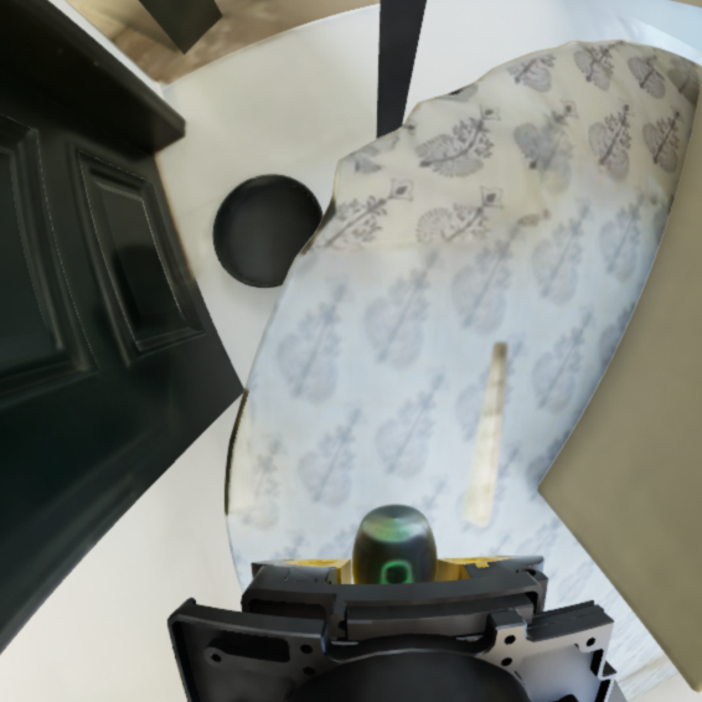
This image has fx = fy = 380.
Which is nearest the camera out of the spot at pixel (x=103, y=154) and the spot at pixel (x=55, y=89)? The spot at pixel (x=55, y=89).
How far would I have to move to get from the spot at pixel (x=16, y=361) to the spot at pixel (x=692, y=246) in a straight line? 585 mm.
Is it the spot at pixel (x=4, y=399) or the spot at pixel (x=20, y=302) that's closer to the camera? The spot at pixel (x=4, y=399).
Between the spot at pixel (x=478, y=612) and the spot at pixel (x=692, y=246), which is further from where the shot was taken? The spot at pixel (x=692, y=246).
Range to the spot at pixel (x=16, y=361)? 300 mm.
